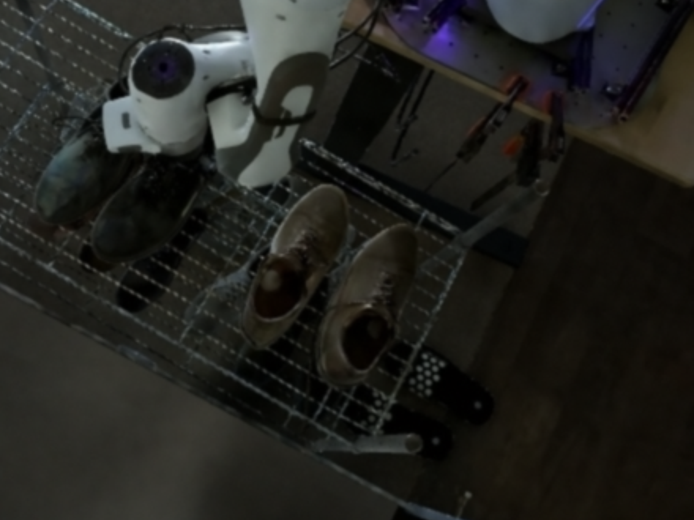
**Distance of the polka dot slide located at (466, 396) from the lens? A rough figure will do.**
1.9 m

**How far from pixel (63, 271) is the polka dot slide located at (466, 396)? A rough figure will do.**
1.0 m

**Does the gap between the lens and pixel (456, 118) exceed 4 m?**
no

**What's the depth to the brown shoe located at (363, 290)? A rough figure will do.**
1.2 m

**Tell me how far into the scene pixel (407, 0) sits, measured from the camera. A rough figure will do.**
1.1 m

